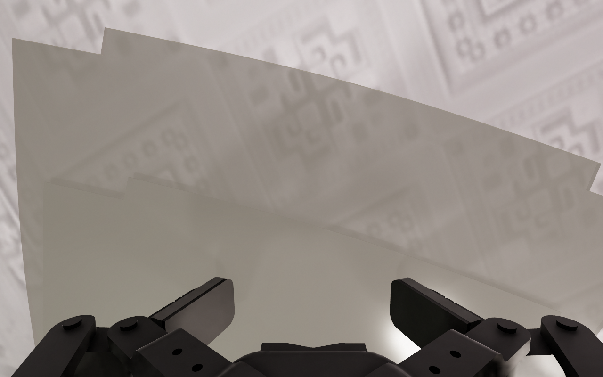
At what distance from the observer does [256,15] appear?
0.12 m

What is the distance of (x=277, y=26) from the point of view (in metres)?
0.12

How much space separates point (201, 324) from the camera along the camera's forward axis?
11.4cm

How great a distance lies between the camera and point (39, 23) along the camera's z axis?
0.13m

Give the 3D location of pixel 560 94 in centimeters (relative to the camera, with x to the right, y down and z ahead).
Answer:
(10.9, -4.0, 12.2)

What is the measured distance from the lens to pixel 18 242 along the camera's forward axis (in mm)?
142

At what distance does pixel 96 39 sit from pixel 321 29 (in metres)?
0.10

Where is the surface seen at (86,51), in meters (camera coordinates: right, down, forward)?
(-0.094, -0.060, 0.127)

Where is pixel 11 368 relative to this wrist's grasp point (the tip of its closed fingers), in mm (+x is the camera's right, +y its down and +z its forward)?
(-159, 49, 0)

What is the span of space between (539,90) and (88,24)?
19.5 cm

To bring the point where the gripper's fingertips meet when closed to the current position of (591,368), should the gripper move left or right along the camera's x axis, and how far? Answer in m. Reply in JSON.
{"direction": "right", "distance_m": 0.068}

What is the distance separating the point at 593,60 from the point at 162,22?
0.593 feet

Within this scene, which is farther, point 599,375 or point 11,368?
point 11,368

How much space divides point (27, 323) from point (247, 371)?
15.7cm

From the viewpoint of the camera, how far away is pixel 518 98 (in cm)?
12.3

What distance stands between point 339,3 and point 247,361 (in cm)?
13.4

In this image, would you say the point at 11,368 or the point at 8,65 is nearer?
the point at 8,65

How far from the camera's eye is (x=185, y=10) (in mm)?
123

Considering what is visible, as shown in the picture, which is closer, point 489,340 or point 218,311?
point 489,340

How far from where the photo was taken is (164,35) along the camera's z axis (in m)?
0.12

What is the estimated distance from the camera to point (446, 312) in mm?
101

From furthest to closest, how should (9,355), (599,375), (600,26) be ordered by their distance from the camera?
(9,355) → (600,26) → (599,375)

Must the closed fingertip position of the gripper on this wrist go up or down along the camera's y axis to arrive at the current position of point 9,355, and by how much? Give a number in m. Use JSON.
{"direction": "down", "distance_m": 0.041}

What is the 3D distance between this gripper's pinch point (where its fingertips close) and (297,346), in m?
0.07

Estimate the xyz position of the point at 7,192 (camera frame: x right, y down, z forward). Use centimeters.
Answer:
(-14.1, 0.2, 13.9)

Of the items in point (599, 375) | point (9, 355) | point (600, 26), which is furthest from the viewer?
point (9, 355)
